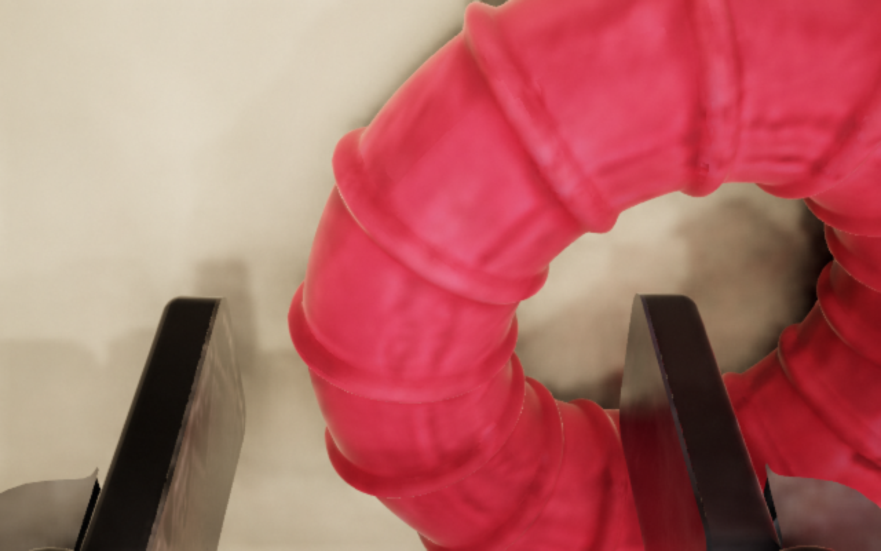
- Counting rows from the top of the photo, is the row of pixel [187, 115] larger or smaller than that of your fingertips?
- The row number is smaller for pixel [187, 115].
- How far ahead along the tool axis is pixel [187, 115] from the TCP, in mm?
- Approximately 10 mm.
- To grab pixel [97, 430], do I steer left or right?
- Left, I think.
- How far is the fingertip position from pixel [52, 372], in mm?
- That's about 55 mm.
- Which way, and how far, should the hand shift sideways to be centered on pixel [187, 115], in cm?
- For pixel [187, 115]: 2.9 cm left.
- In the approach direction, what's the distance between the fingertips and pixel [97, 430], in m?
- Approximately 0.009 m.
